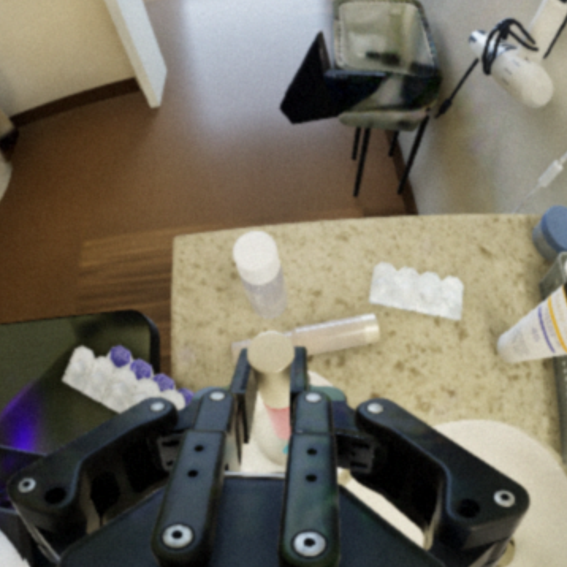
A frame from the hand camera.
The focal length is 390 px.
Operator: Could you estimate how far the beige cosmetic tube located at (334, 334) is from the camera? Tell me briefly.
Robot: Roughly 34.6 cm.
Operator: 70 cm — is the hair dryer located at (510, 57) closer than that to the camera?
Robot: Yes
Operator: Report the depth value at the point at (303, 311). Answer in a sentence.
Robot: That's 38.4 cm.
